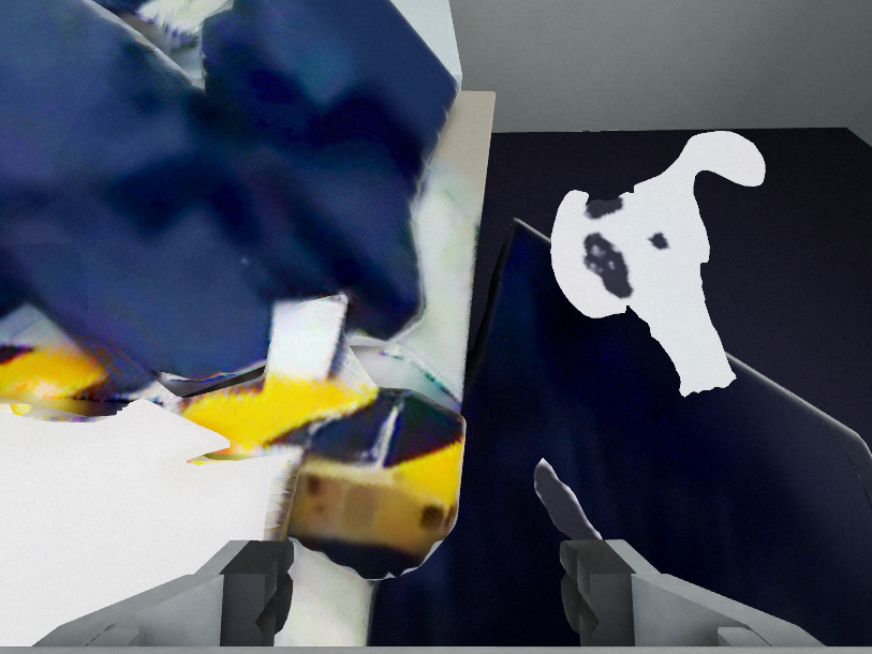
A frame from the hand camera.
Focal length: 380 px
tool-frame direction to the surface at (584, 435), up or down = down
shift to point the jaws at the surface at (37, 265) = 0.275m left, then 0.116m up
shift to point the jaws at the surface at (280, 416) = 0.096m left, then 0.012m up
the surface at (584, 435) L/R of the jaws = right
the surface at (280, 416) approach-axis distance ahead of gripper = 0.156m
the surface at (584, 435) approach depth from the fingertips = 0.218m
